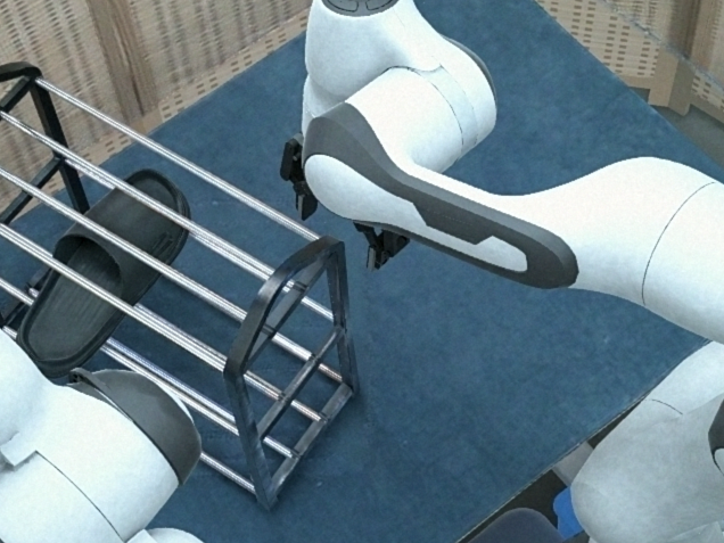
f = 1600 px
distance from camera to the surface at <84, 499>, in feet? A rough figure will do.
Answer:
Around 4 feet
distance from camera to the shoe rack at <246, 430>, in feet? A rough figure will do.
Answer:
Around 6 feet
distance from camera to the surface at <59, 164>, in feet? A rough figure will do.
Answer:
Around 6 feet
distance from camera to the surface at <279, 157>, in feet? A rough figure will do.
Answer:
Around 7 feet
